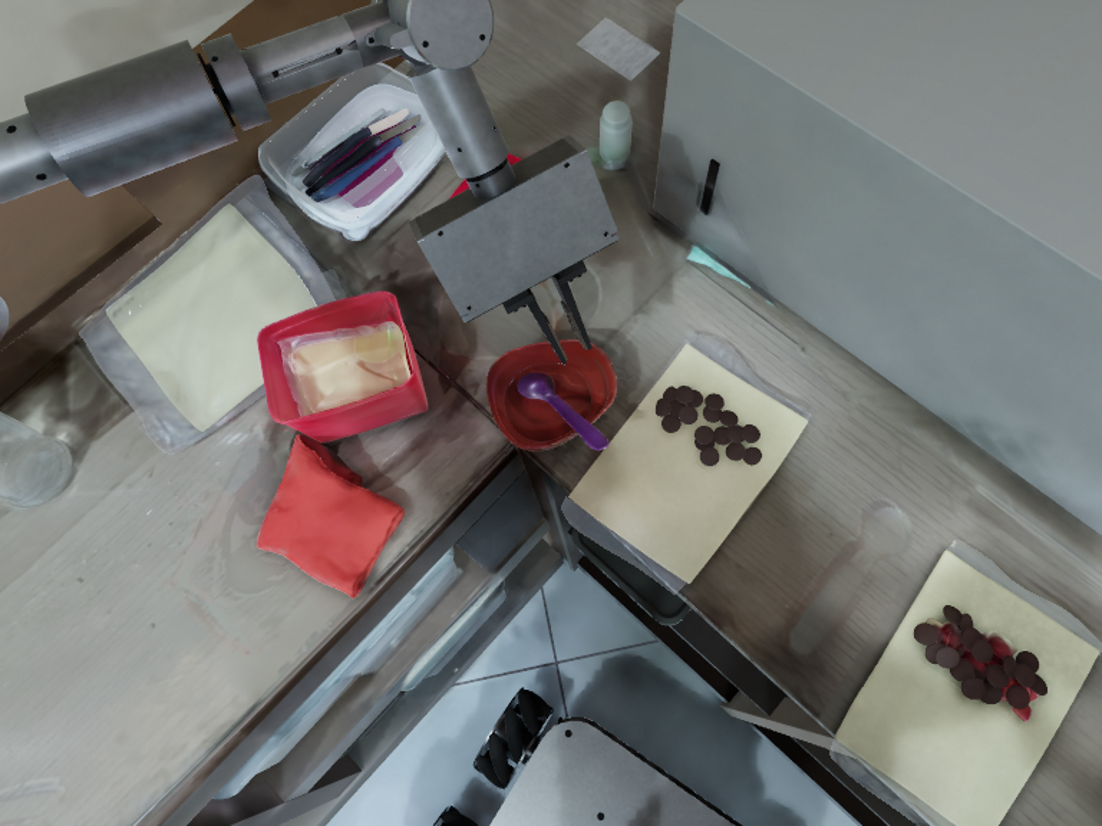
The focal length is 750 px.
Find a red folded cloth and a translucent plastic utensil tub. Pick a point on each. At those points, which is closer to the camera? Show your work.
Red folded cloth: pixel (317, 514), depth ~ 81.9 cm
Translucent plastic utensil tub: pixel (306, 129), depth ~ 98.8 cm
Compare the depths: 81.9 < 98.8
Closer: red folded cloth
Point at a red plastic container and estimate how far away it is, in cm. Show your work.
Position in the image: (378, 306)
Edges: (265, 390), (413, 348)
Span in the image = sqrt((413 - 265)**2 + (390 - 348)**2) = 154 px
Physical span ~ 16.2 cm
Distance from the camera = focal length * physical span / span in the image = 750 * 16.2 / 154 = 78.9 cm
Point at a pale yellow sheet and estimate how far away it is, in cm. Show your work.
Position in the image: (647, 525)
Edges: (616, 554), (756, 376)
Span in the image = sqrt((756 - 616)**2 + (554 - 376)**2) = 226 px
Physical span ~ 26.1 cm
Distance from the camera = focal length * physical span / span in the image = 750 * 26.1 / 226 = 86.6 cm
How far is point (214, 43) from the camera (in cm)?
43.5
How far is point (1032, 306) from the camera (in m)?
0.617
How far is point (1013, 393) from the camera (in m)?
0.713
